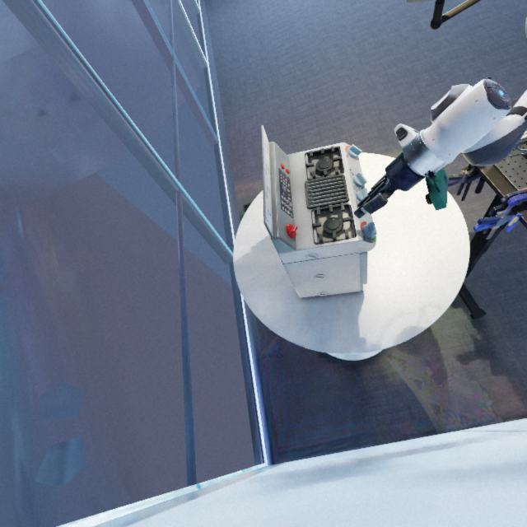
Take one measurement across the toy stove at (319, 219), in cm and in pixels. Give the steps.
True size ~ 50.7 cm
Opposite edges: (317, 148), (322, 295)
Apparent size = sqrt((322 - 317)**2 + (295 - 148)**2) = 147 px
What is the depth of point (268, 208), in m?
0.854
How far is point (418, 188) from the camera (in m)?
1.299
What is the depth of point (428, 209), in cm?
124.7
